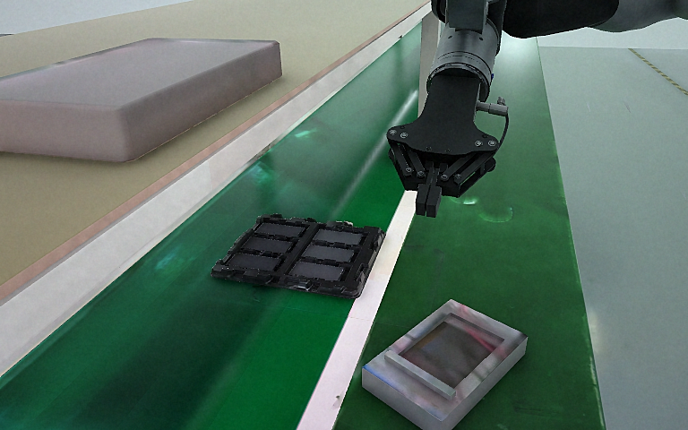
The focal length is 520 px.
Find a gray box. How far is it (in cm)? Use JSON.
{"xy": [449, 372], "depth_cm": 64.0}
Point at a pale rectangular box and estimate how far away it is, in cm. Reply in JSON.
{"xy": [37, 109], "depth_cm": 26.0}
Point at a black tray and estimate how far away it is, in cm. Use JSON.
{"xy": [365, 262], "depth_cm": 89.3}
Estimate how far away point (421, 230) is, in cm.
101.0
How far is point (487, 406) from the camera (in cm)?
62.6
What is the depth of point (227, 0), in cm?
105.2
